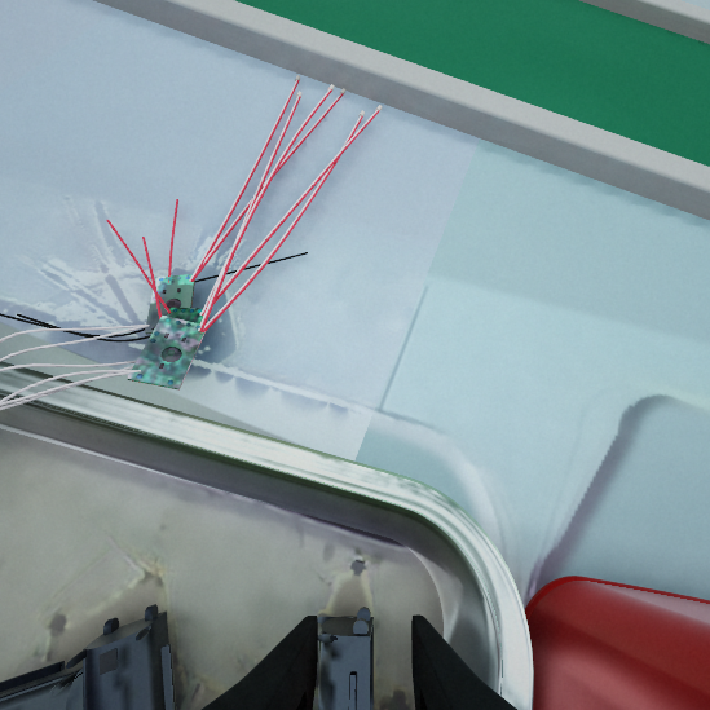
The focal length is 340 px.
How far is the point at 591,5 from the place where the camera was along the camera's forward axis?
0.25 metres

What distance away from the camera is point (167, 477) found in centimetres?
11.6

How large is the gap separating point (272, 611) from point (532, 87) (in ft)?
0.99

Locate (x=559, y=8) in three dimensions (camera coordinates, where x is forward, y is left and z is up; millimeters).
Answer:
(248, -156, 262)

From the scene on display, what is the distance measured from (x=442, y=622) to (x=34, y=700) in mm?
104

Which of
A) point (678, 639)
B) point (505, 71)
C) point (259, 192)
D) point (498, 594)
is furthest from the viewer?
point (505, 71)

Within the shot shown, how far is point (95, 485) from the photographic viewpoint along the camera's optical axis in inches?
4.48

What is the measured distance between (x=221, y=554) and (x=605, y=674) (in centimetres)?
10.4

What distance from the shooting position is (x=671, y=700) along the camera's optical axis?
0.195ft

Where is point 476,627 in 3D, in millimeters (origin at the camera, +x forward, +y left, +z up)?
(93, -35, -77)

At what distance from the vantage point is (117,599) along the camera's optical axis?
4.04 inches

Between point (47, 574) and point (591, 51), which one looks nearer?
point (47, 574)

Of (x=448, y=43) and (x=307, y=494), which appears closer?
(x=307, y=494)

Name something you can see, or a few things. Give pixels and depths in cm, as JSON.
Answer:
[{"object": "steel tray", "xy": [484, 636], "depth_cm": 9.0}, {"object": "green circuit board", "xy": [151, 366], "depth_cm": 11.3}]

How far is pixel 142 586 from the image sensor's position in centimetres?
10.4

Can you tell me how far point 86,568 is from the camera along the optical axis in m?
0.10

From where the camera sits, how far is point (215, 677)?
97mm

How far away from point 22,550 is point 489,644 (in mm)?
137
